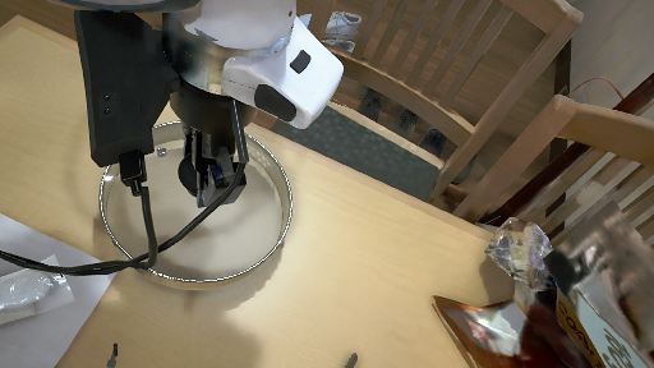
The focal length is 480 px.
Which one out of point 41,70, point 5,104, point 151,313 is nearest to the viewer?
point 151,313

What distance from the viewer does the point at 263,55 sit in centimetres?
32.1

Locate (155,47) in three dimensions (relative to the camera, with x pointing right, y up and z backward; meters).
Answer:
(-0.122, 0.097, -0.344)

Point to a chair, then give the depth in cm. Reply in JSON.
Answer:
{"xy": [388, 161], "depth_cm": 107.7}

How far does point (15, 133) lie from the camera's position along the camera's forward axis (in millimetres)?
557

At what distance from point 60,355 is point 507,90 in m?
0.887

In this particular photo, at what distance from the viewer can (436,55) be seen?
6.953 feet

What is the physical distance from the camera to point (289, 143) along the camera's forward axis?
2.159 ft

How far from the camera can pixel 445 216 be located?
66.5 centimetres

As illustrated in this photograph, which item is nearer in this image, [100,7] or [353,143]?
[100,7]

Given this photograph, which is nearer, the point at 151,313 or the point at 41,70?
the point at 151,313

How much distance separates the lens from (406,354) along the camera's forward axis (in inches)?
21.46

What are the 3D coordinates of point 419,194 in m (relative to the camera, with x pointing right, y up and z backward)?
(0.204, -0.024, -1.068)

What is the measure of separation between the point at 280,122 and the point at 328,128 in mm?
109

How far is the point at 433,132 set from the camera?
1.780 meters

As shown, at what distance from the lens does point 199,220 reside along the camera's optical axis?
33.8 cm

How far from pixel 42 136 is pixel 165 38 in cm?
32.8

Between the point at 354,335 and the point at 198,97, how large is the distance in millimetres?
323
